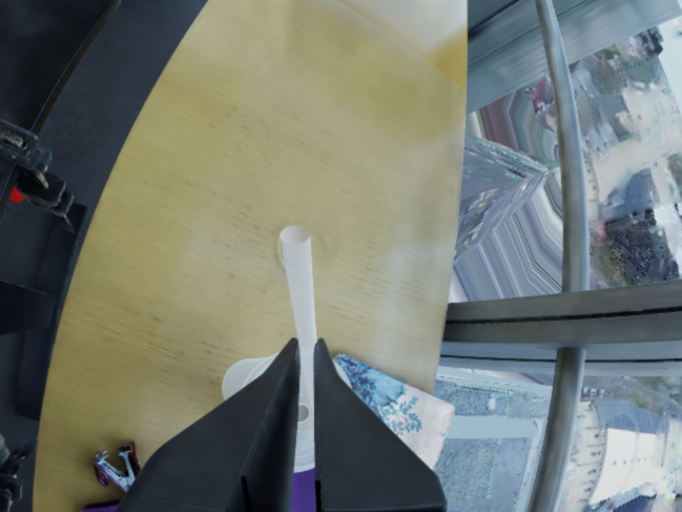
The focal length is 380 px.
The distance between the lens and the surface at <98, 435> is twenty-eight centimetres.
As the crow flies, the surface at <192, 404> to the small metal clip seen at <100, 469> is eleven centimetres.
Measured from the camera, the surface at <37, 224> is eighty-two centimetres away.
From the viewpoint of this photo, the long thin white strip seen at <303, 281> is ten centimetres away.
In terms of distance to the camera, between the small metal clip seen at <100, 469> and the surface at <267, 193> the larger belongs to the surface at <267, 193>.
